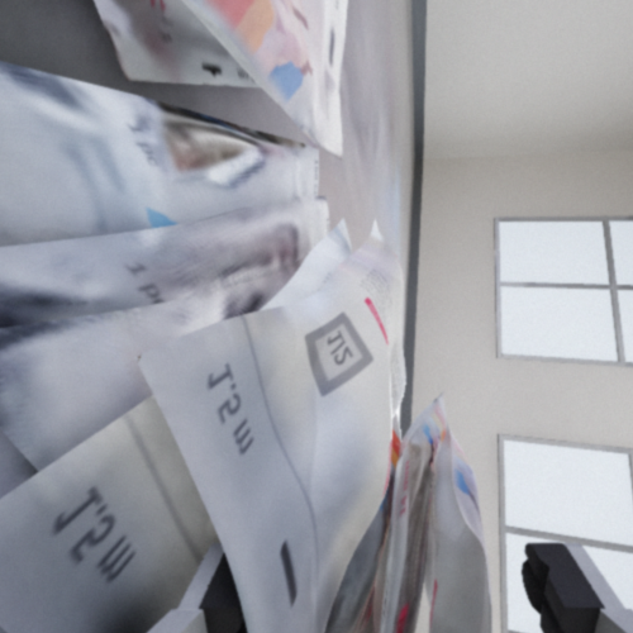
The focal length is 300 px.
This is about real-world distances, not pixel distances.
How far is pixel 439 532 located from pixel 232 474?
0.20m

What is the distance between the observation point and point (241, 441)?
0.08m

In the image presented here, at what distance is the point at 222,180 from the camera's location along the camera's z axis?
159 millimetres

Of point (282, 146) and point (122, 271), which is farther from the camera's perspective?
point (282, 146)

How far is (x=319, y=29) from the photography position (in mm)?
206

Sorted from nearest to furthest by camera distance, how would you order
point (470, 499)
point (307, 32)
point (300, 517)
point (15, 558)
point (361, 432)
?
point (15, 558) → point (300, 517) → point (361, 432) → point (307, 32) → point (470, 499)

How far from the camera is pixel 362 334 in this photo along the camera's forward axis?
13.5 cm

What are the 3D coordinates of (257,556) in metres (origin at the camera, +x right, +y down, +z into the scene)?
(-0.012, 0.058, 0.079)

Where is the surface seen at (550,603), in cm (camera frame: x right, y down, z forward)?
(6.1, 7.4, 6.9)

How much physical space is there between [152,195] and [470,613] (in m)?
0.25

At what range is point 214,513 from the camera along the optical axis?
0.229ft

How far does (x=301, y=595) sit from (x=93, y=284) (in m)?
0.12

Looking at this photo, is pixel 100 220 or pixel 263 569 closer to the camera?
pixel 263 569

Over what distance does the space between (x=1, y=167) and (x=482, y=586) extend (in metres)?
0.25

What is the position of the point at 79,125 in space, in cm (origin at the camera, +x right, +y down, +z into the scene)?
(-7.5, -6.4, 11.2)

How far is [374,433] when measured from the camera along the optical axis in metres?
0.13

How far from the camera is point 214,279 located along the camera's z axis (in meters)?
0.13

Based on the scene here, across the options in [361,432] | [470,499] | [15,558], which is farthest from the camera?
[470,499]

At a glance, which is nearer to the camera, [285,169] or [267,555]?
[267,555]

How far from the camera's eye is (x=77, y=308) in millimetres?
96

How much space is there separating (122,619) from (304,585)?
50 millimetres

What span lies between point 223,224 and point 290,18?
4.94 inches

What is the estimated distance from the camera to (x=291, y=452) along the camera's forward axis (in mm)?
104
